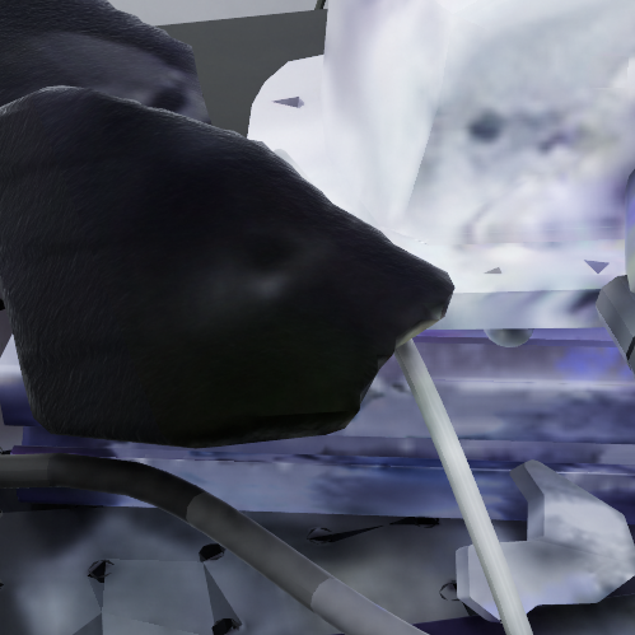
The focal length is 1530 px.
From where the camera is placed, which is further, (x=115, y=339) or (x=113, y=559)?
(x=113, y=559)

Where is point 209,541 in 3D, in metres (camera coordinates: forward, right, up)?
(0.366, -0.026, -0.054)

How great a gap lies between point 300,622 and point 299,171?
106 millimetres

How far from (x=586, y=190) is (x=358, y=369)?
0.304 feet

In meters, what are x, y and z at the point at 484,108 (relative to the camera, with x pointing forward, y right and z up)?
(0.325, 0.036, 0.045)

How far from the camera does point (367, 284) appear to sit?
28.8cm

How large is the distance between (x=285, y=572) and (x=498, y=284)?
0.087 m

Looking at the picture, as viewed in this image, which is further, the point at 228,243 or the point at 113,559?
the point at 113,559

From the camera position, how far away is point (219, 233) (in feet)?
0.972

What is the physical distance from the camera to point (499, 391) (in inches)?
13.27

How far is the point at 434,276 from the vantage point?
0.295m

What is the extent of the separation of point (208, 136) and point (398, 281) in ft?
0.200

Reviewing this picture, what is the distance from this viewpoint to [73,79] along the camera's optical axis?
418mm

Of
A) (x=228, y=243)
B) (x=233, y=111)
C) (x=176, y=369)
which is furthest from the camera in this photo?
(x=233, y=111)

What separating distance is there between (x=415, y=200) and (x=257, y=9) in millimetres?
816

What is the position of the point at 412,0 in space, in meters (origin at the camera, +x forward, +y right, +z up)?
(0.328, 0.021, 0.068)

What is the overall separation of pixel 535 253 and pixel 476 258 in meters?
0.013

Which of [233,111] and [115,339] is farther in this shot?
[233,111]

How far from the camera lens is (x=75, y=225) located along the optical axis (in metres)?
0.314

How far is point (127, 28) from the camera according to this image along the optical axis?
1.495ft

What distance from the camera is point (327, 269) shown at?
29.0 centimetres

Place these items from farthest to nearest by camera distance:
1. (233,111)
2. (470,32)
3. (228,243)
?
(233,111) > (470,32) > (228,243)

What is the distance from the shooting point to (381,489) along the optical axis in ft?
1.166
